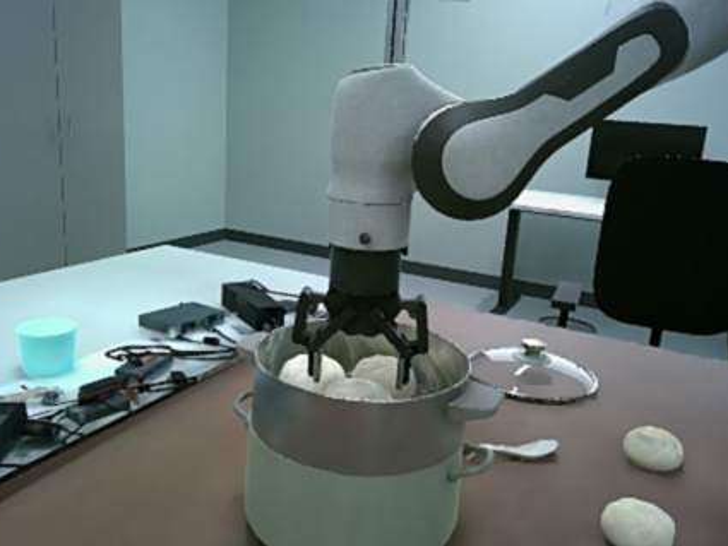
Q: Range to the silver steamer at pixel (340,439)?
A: 24.7 inches.
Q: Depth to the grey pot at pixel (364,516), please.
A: 25.4 inches.
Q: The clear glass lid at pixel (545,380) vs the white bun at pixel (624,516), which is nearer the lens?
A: The white bun.
